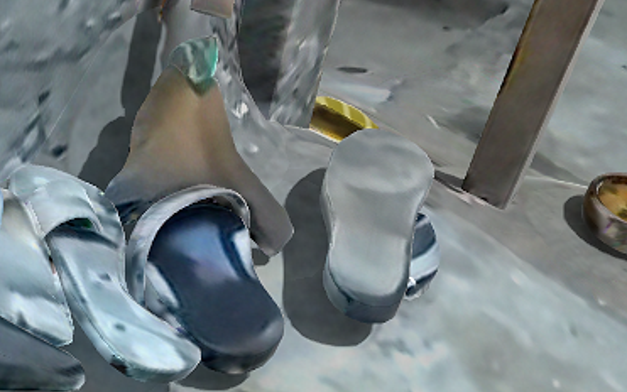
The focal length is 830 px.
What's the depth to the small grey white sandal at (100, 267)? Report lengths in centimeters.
Its depth is about 58.3 centimetres.

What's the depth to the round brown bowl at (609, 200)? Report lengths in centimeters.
Its depth is about 91.8 centimetres.

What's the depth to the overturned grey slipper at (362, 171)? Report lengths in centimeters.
Its depth is about 73.8 centimetres.

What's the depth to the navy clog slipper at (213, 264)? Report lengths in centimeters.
Its depth is about 61.2 centimetres.

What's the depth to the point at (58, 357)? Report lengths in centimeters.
Its depth is about 52.3 centimetres.

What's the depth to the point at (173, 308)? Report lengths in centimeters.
Its depth is about 57.2 centimetres.

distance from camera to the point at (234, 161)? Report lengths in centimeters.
It's roughly 67.0 centimetres from the lens.

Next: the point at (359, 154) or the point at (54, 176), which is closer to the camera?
The point at (54, 176), by the look of it.

